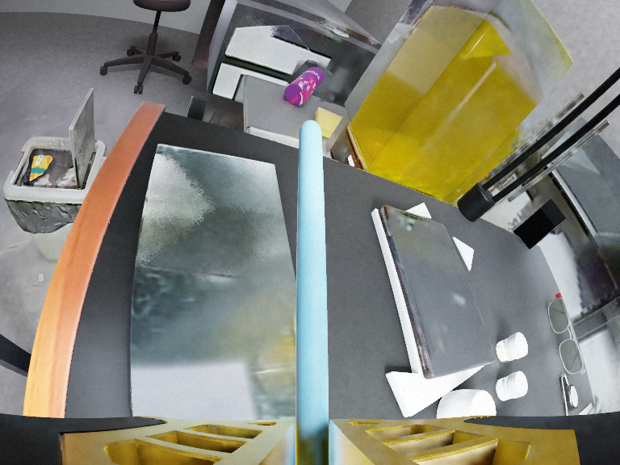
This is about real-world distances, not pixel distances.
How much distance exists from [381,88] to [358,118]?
0.066 meters

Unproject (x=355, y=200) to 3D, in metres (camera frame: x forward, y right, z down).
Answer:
(0.263, 0.041, -0.029)

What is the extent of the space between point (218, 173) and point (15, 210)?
736 mm

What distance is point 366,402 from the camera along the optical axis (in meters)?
0.155

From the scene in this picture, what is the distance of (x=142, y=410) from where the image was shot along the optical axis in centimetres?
9.9

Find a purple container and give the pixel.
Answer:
[308,86]

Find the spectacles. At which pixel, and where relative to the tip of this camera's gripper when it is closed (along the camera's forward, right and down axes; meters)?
(575, 364), offset (0.206, 0.370, 0.133)

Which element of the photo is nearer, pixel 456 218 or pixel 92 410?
pixel 92 410

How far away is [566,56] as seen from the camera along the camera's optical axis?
245 millimetres

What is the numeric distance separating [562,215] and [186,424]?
1.699 feet

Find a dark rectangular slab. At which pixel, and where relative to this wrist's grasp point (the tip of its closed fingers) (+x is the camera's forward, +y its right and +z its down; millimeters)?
(436, 282), offset (160, 101, -12)

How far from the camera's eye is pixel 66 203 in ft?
1.814

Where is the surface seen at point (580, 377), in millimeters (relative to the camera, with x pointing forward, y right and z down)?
(296, 438, 234)

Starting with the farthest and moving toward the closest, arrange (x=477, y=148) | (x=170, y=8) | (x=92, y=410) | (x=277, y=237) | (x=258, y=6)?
(x=170, y=8) → (x=258, y=6) → (x=477, y=148) → (x=277, y=237) → (x=92, y=410)

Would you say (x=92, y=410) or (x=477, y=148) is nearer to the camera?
(x=92, y=410)

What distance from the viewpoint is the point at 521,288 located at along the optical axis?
330 millimetres

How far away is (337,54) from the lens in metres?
0.853

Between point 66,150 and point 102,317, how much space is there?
2.636 ft

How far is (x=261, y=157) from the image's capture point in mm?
241

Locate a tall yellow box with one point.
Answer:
[433,106]

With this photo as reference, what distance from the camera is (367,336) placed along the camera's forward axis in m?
0.184
